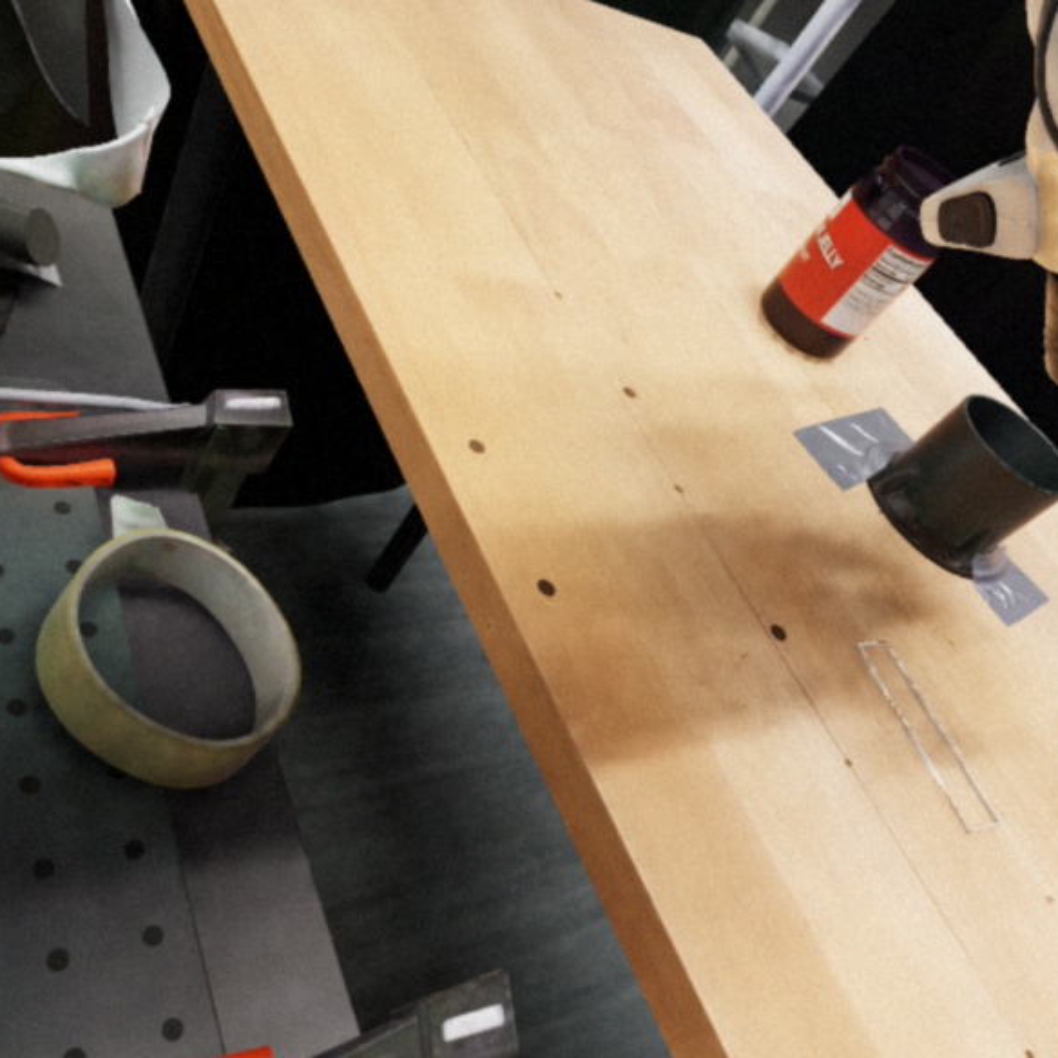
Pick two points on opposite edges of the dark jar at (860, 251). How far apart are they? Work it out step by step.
Actual span ≈ 7.0 cm
Edge pixels: (824, 218), (904, 291)
Apparent span = √((904 − 824)² + (291 − 218)²) = 108 px
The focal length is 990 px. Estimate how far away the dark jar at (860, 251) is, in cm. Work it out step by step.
Distance from the camera = focal length × actual span / apparent span = 990 × 7.0 / 108 = 64.2 cm
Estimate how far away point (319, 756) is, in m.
1.329
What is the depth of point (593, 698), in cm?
40.4
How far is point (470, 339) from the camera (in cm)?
52.0
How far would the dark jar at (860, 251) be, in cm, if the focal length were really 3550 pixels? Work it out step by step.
Distance from the camera = focal length × actual span / apparent span = 3550 × 7.0 / 108 = 230.1 cm
